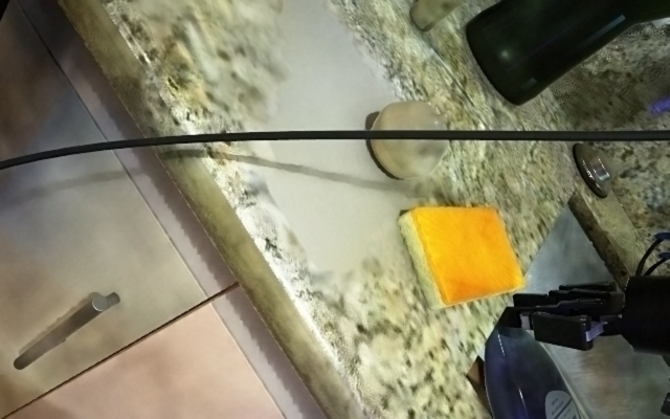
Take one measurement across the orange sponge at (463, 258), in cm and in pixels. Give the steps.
Real span ≈ 6.9 cm
Endpoints: (445, 207), (478, 299)
Apparent span = √((478 - 445)² + (299 - 207)²) = 98 px
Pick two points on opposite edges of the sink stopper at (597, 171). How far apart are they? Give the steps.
Real span ≈ 7.3 cm
Endpoints: (583, 143), (608, 193)
Apparent span = √((608 - 583)² + (193 - 143)²) = 56 px
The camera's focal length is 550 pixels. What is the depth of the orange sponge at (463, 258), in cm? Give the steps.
Distance from the camera = focal length · real span / apparent span = 550 · 6.9 / 98 = 38.7 cm
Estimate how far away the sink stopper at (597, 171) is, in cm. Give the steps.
Distance from the camera = focal length · real span / apparent span = 550 · 7.3 / 56 = 71.7 cm
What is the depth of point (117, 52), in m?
0.29
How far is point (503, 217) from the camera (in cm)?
50.1
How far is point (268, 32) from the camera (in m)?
0.37
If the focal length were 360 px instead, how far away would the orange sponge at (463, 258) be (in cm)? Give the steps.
Distance from the camera = focal length · real span / apparent span = 360 · 6.9 / 98 = 25.3 cm
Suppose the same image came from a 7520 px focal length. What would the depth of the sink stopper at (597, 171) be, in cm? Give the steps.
Distance from the camera = focal length · real span / apparent span = 7520 · 7.3 / 56 = 980.3 cm
